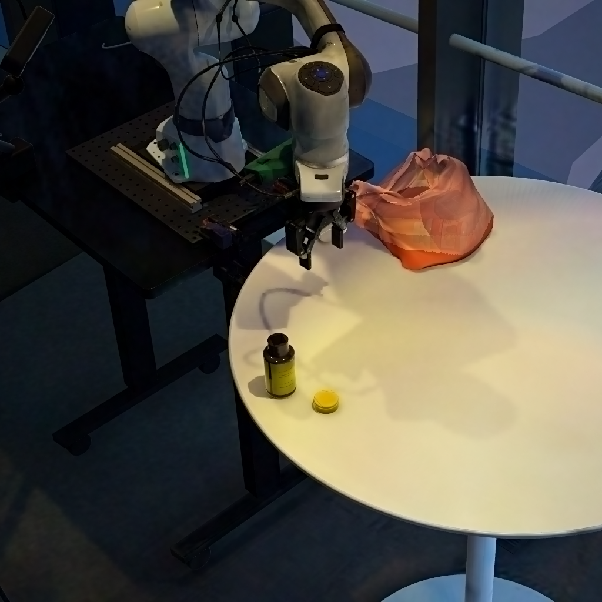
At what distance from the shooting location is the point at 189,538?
3101 mm

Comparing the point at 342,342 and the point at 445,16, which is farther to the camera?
the point at 445,16

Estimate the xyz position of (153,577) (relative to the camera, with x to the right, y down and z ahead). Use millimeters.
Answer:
(-360, 673, 3136)

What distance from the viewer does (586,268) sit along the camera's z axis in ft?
7.539

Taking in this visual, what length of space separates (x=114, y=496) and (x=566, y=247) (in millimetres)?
1515

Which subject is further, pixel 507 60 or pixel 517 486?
pixel 507 60

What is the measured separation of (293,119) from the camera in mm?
1946

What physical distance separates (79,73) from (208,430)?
3.405 feet

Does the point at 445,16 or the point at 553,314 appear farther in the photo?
the point at 445,16

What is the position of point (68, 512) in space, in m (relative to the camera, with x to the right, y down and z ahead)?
(-0.598, 0.545, 3.308)

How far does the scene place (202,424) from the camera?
352.9 centimetres

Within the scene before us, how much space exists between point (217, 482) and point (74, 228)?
1.019 metres

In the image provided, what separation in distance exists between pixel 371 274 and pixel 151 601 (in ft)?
3.908

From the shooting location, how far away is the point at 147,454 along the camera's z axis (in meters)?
3.452

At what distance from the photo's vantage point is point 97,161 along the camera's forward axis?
2746mm

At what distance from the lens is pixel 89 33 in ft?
10.532

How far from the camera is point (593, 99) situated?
3020mm
